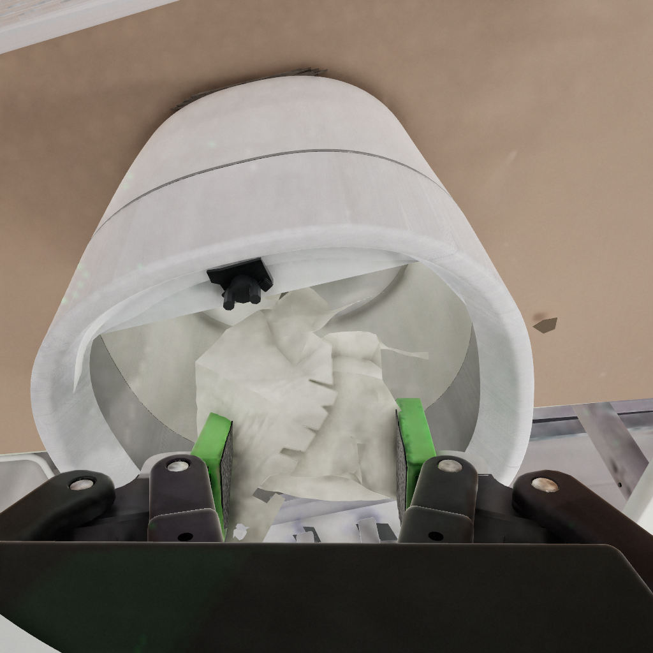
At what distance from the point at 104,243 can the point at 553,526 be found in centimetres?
12.2

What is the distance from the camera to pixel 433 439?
219 millimetres

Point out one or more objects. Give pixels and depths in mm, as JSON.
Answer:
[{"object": "crumpled paper", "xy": [333, 406], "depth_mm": 149}]

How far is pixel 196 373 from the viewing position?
0.497ft

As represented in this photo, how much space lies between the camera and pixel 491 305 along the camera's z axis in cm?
13.5

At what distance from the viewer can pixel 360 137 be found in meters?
0.164

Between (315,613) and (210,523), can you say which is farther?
(210,523)

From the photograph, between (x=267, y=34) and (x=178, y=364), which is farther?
(x=178, y=364)

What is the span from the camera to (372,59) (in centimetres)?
22.8

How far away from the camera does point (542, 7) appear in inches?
8.73

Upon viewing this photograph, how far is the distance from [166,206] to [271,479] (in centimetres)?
7.8

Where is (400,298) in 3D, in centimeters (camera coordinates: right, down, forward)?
(3.7, -1.4, 28.1)

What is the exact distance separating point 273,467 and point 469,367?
98 mm

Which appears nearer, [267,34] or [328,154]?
[328,154]

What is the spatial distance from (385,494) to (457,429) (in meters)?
0.066

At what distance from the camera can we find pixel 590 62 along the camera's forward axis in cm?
23.6

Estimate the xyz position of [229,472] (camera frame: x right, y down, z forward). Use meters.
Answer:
(-0.025, 0.037, 0.143)

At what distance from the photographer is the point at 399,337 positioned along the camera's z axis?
0.876 ft
